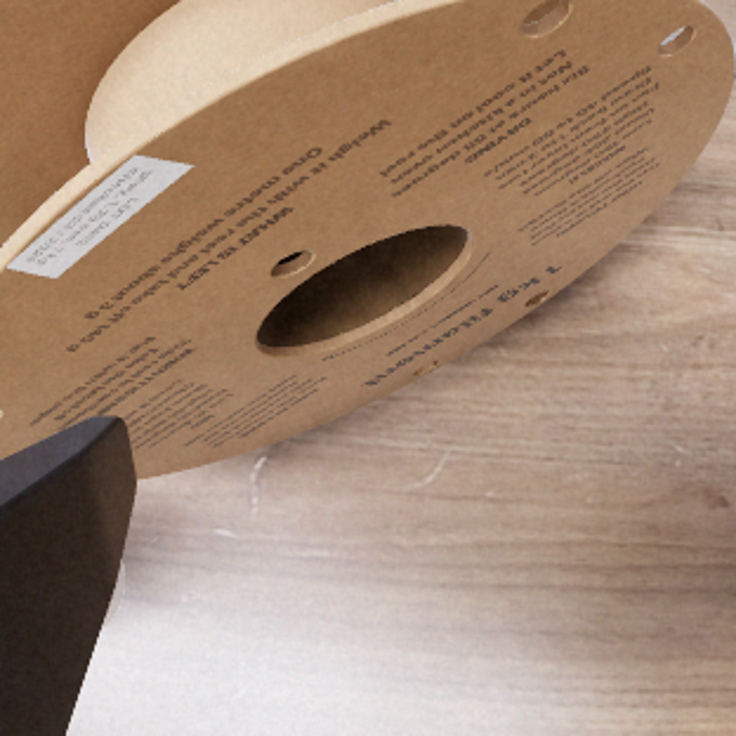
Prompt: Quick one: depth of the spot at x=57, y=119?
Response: 20.2 centimetres

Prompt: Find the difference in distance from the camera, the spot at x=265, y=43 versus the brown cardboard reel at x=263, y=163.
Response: 4.0 centimetres

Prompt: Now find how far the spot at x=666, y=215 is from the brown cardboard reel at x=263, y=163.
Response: 21.6 centimetres

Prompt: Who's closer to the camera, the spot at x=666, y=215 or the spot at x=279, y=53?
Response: The spot at x=279, y=53

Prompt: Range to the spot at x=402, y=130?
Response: 14.9 centimetres

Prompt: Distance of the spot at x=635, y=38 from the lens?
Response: 15.5 centimetres

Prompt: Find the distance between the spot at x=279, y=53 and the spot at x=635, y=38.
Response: 7.3 centimetres

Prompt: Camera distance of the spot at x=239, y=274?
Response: 17.2 centimetres

